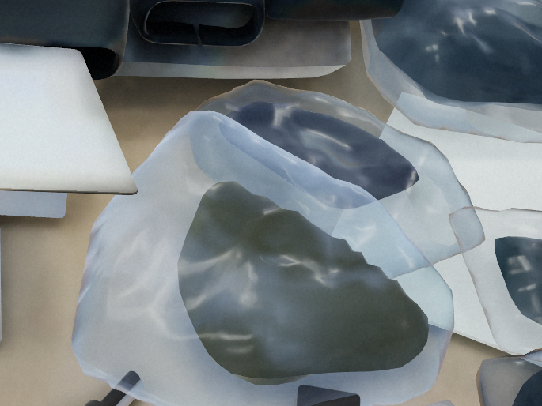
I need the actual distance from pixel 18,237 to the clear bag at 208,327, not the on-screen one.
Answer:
8.7 cm
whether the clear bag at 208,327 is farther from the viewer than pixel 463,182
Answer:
No
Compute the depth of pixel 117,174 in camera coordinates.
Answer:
46.0 cm
